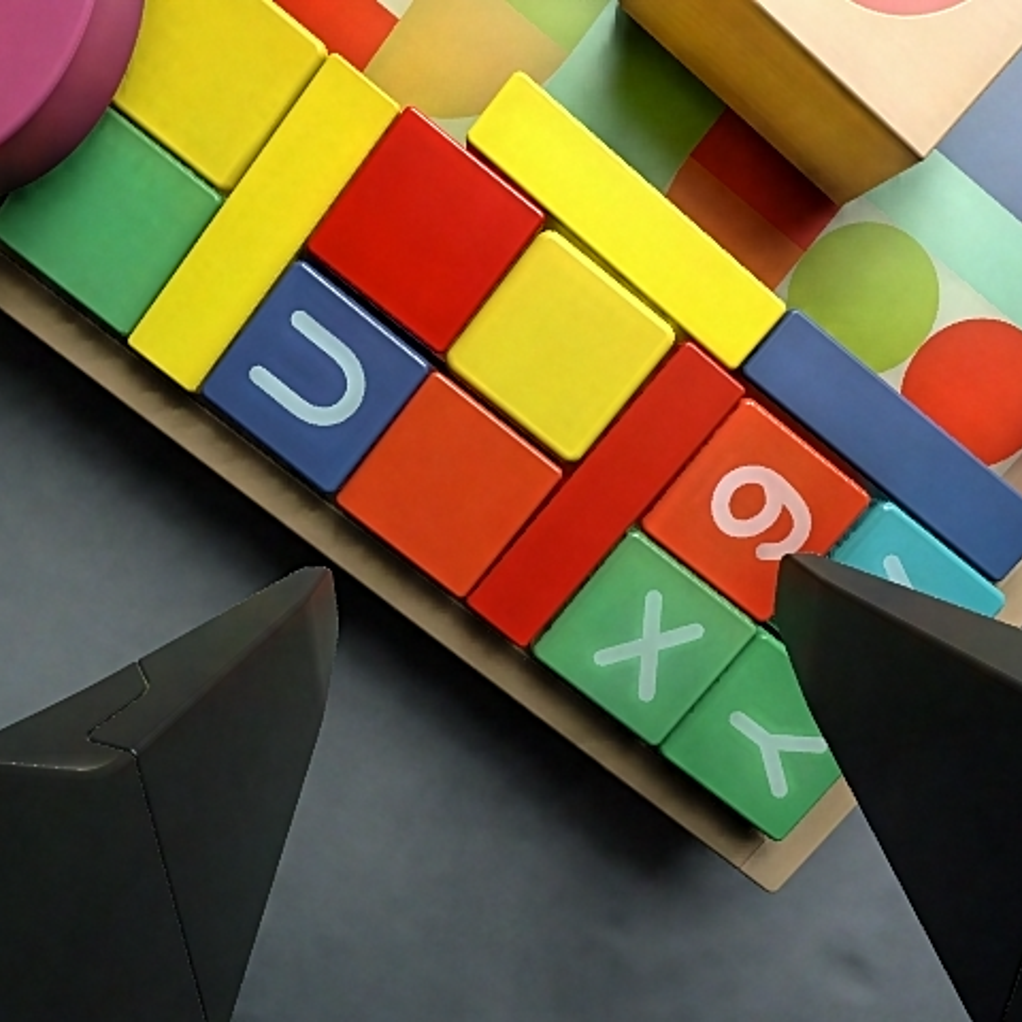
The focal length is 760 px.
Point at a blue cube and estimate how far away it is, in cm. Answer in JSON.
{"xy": [324, 358], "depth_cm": 12.9}
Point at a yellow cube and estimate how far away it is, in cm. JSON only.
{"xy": [518, 345], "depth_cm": 12.8}
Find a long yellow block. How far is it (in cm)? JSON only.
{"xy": [228, 258], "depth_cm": 12.7}
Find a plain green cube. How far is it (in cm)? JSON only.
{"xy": [128, 190], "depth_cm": 12.6}
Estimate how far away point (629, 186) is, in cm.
12.4
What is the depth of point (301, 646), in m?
0.092
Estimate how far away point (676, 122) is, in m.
0.150
